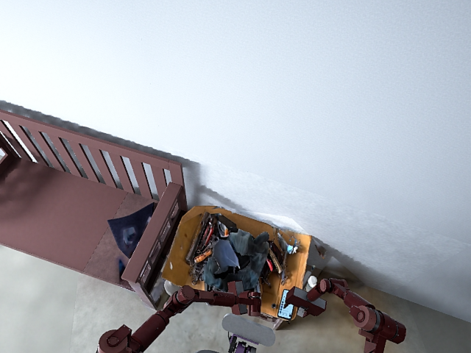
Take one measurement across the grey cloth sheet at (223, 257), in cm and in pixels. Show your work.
True span ≈ 18.2 cm
Endpoints: (219, 239), (227, 269)
Span in pixels = √((227 - 219)² + (269 - 239)²) = 31 px
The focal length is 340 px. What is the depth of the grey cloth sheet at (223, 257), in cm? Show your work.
Distance = focal length · true span / span in pixels = 340 · 18.2 / 31 = 199.6 cm
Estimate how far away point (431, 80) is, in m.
1.04
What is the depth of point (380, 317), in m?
1.02
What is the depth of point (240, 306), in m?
1.68
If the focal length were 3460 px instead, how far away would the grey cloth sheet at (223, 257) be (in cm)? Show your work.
Distance = focal length · true span / span in pixels = 3460 · 18.2 / 31 = 2031.4 cm
